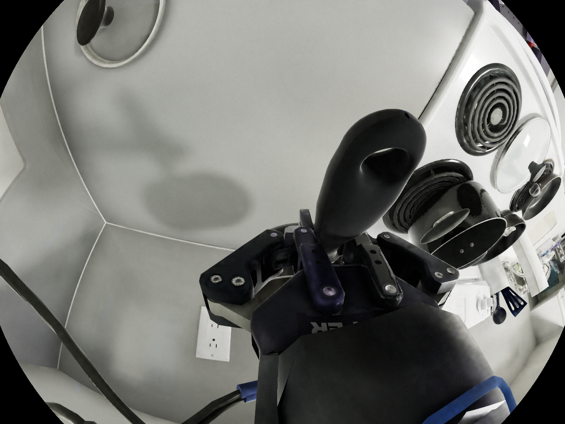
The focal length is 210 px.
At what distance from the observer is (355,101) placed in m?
0.232

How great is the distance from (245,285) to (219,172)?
27.8 centimetres

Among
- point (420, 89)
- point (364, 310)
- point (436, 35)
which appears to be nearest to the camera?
point (364, 310)

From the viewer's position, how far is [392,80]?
20.2cm

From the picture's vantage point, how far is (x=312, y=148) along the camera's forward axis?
29.1cm

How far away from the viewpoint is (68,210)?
28.6 centimetres

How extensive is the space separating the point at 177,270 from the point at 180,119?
341 millimetres

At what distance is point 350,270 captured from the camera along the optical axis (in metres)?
0.095

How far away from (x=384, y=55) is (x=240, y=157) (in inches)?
9.67

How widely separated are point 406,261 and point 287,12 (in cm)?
25.3

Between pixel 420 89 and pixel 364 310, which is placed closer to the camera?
pixel 364 310

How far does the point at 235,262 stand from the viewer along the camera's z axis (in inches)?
3.72

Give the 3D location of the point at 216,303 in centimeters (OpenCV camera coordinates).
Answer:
(-2.8, 3.9, 8.1)

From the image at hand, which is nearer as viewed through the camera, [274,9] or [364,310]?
[364,310]

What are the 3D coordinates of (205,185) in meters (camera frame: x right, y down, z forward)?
(-0.135, -0.047, 0.348)

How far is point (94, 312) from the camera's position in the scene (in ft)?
0.989

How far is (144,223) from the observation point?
443 millimetres
